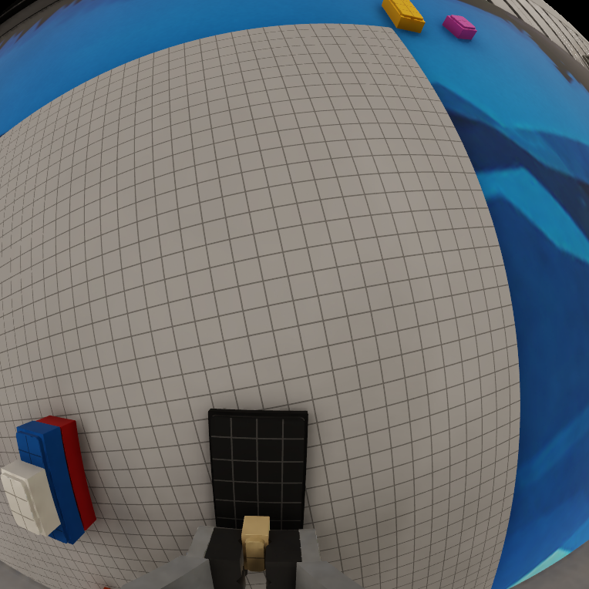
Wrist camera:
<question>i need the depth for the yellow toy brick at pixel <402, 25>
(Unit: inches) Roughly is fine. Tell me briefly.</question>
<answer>Maybe 3 inches.</answer>
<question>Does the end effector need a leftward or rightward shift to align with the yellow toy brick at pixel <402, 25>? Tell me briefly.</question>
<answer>Right, that's it.</answer>
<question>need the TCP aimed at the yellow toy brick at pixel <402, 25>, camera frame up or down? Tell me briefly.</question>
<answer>Move the hand up.</answer>
